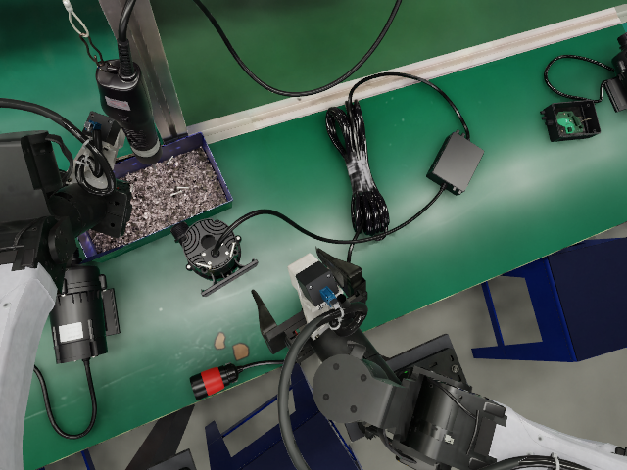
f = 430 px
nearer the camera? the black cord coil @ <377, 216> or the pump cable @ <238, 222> the pump cable
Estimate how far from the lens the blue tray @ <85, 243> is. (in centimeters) 64.3 cm
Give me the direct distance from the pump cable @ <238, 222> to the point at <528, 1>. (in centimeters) 82.5 cm
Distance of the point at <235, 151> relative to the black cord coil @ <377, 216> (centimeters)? 26.6 cm
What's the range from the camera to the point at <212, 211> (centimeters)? 68.4 cm
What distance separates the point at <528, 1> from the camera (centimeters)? 90.1 cm
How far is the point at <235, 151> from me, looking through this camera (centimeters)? 74.2 cm
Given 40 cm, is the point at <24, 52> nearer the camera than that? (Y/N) N
